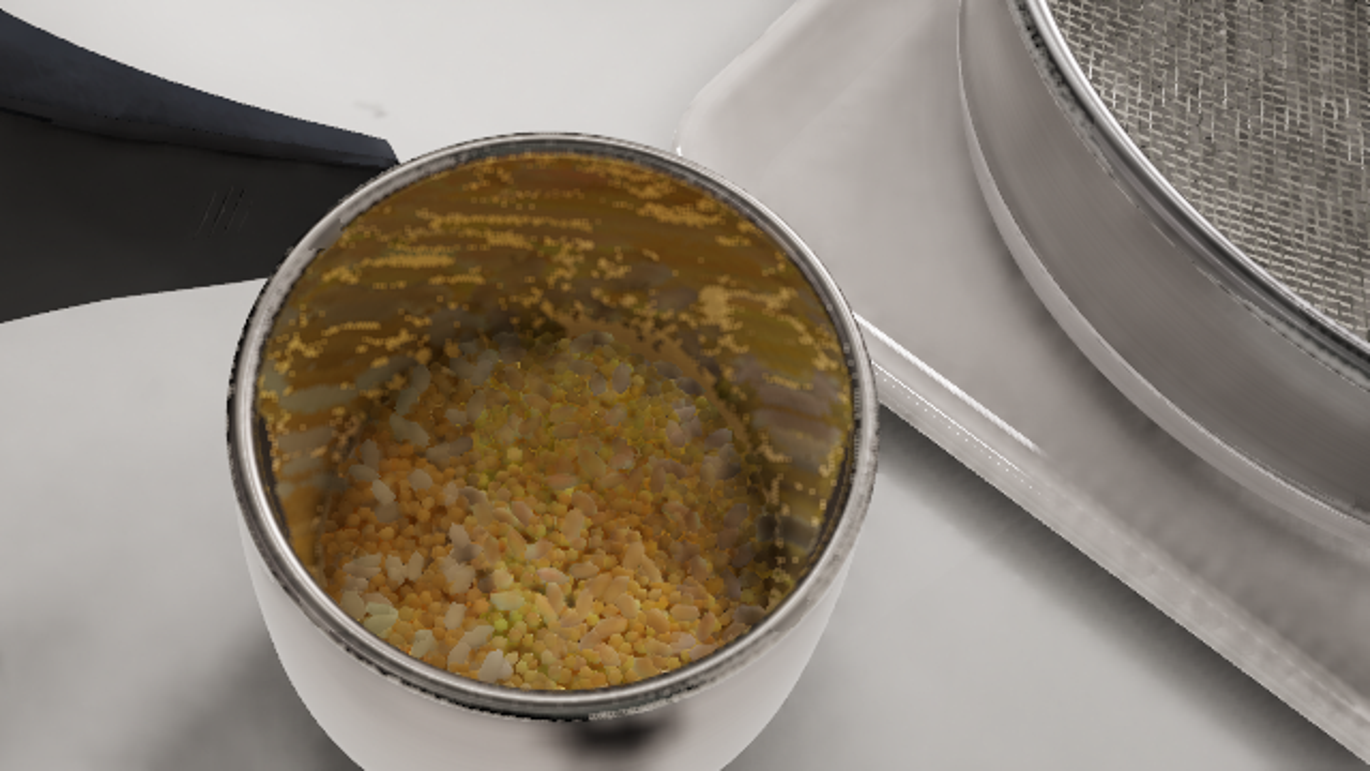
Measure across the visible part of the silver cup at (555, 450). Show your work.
Physical size ≈ 6.5 cm
Edges: (226, 450), (879, 450)
Size in pixels = 879 − 226 = 653 px
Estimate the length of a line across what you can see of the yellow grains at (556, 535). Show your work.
Physical size ≈ 2.1 cm
Edges: (488, 484), (613, 578)
Size in pixels = √((613 − 488)² + (578 − 484)²) = 156 px
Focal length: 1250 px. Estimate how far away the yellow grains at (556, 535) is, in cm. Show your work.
Depth = focal length × physical size / size in pixels = 1250 × 2.1 / 156 = 16.8 cm
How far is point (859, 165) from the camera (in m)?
0.241
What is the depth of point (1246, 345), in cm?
18.7
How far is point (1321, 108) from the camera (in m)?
0.252
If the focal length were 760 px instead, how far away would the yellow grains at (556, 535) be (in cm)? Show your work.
Depth = focal length × physical size / size in pixels = 760 × 2.1 / 156 = 10.2 cm
